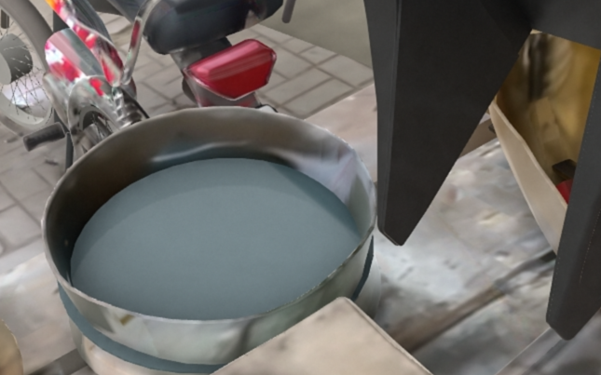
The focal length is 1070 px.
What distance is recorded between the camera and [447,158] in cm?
32.0

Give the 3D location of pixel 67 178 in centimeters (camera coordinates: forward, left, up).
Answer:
(52.3, 11.5, 0.5)

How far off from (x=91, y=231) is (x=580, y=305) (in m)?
0.313

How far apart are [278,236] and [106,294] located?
0.087 metres

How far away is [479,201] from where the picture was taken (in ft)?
1.914

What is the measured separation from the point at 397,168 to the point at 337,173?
229 millimetres

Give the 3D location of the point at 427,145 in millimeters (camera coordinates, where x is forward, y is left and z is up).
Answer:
(311, -37, 12)

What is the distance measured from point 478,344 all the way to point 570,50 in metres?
0.162

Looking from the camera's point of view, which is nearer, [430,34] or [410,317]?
[430,34]

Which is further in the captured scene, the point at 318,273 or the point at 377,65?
the point at 318,273

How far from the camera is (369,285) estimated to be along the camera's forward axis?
0.504 metres

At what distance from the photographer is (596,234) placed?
0.858 ft

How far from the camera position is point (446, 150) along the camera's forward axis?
1.044ft

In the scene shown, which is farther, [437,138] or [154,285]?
[154,285]

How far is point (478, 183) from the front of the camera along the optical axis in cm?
59.7

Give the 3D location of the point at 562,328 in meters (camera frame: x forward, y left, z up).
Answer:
(0.271, -0.065, -0.035)

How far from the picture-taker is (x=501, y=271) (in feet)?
1.748

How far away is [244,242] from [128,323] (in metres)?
0.086

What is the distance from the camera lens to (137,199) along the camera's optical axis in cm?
54.7

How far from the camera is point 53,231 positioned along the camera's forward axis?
1.658 ft
